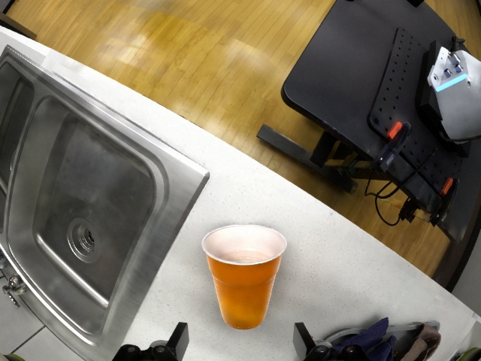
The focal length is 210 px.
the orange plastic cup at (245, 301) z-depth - 20cm
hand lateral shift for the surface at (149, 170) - Left 12cm
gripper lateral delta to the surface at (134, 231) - Left 22cm
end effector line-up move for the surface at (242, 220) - Right 0cm and up 9cm
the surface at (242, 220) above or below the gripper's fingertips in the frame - Above
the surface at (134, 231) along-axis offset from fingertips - 24cm
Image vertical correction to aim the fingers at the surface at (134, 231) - Up
